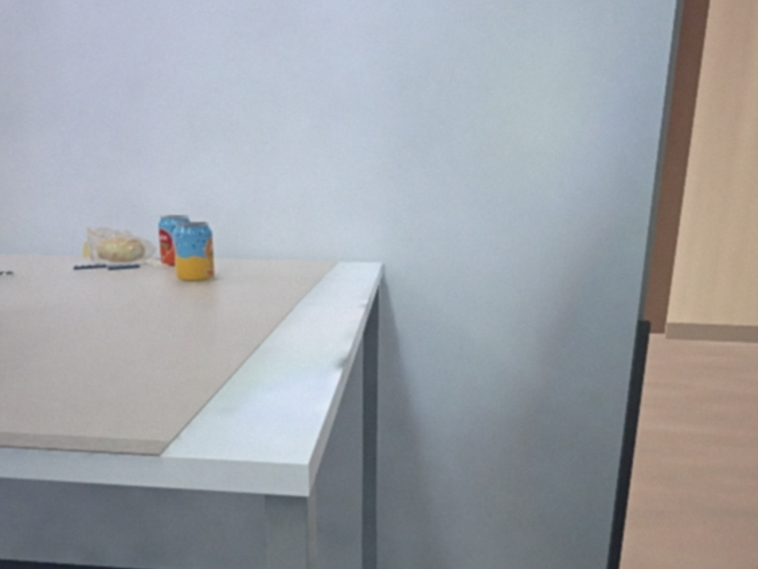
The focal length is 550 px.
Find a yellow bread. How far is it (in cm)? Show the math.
Location: (128, 253)
Edges: (83, 244), (155, 248)
Size in the image = √((155 − 83)² + (248 − 244)²) = 72 px
Real size ≈ 13.4 cm
Depth = focal length × real size / size in the image = 550 × 13.4 / 72 = 102.4 cm
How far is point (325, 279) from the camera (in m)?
0.941
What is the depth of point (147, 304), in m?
0.741
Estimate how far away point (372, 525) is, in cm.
114.7
